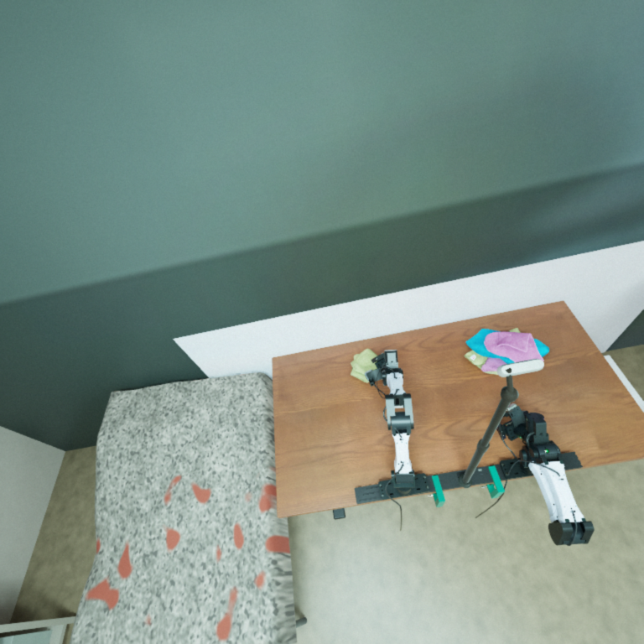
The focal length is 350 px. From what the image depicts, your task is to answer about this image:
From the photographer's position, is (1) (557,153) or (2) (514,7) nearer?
(2) (514,7)

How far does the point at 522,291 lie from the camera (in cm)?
175.8

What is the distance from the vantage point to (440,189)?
1244 millimetres

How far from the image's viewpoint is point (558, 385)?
5.261 feet

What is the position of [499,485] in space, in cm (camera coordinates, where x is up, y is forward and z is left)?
(-64.5, 138.3, -70.1)

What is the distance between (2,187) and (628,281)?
8.697 feet

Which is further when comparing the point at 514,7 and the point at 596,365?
the point at 596,365

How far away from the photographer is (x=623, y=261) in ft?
5.46

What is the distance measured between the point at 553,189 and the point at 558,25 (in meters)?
0.54

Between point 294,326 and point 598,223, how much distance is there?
1.40m

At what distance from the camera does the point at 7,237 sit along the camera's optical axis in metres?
1.20

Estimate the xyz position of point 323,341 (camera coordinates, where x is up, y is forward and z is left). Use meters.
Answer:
(-0.107, 1.906, -0.007)

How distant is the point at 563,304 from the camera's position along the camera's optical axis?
72.54 inches

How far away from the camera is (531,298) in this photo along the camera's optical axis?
5.962 ft

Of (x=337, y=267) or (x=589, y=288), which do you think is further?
(x=589, y=288)

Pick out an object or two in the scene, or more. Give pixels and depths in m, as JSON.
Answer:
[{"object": "purple cloth", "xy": [523, 343], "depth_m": 1.673}, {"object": "blue cloth", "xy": [479, 341], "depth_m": 1.772}]

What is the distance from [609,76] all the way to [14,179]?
1773 mm

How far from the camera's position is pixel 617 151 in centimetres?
120.5
